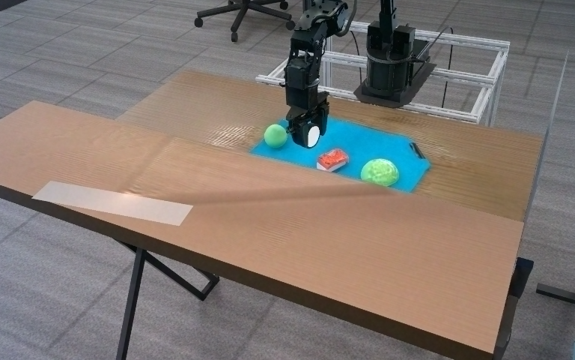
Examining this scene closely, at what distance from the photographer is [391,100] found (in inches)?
46.20

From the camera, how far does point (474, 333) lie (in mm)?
529

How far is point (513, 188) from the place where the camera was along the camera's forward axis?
90.9cm

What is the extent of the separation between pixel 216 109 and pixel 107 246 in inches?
37.65

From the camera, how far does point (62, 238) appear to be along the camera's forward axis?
77.07 inches

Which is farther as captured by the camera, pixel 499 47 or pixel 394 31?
pixel 499 47

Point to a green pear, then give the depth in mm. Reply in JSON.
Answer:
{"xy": [276, 133], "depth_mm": 1008}

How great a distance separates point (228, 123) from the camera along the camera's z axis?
1.120 metres

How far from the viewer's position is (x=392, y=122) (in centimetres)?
109.3

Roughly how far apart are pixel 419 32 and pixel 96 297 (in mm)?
1226

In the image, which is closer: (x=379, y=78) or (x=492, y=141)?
(x=492, y=141)

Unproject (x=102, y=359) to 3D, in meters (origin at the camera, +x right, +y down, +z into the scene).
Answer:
(-0.509, 0.494, 1.540)

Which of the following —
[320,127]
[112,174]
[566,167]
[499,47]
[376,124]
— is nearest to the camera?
[112,174]

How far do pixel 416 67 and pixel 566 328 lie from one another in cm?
89.2

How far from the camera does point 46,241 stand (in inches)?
76.60

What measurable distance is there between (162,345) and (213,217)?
39.86 inches

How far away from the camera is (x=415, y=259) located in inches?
24.05

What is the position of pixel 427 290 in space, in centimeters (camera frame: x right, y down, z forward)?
(14.4, 11.4, 57.5)
